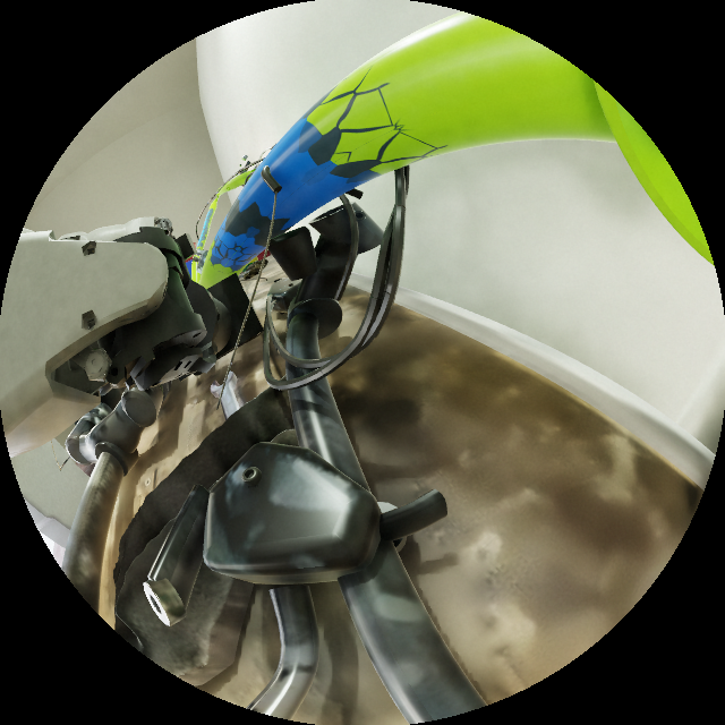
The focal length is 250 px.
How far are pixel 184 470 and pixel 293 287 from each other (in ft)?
0.819

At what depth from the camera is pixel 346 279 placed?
156 mm

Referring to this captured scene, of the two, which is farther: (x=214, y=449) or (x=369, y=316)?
(x=214, y=449)

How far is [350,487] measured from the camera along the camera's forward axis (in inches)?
2.57

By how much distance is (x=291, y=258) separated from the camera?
154mm

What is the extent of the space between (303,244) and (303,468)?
139 millimetres

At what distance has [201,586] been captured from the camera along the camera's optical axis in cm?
6.0

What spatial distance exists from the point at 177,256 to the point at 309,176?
80 mm

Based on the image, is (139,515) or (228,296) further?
(228,296)

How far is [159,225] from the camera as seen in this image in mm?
607

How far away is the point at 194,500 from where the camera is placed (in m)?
0.065

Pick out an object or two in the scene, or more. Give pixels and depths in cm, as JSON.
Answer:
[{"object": "dark bicycle component", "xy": [337, 517], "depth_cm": 5.8}]

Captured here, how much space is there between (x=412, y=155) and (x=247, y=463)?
12.2cm

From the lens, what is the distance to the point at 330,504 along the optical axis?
0.061 metres

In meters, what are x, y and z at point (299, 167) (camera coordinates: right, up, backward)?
(-0.026, 0.081, -0.080)

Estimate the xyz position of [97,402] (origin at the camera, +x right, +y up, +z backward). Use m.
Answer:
(-0.157, -0.024, -0.088)

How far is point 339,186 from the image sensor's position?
0.093 meters

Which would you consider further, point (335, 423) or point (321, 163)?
point (335, 423)
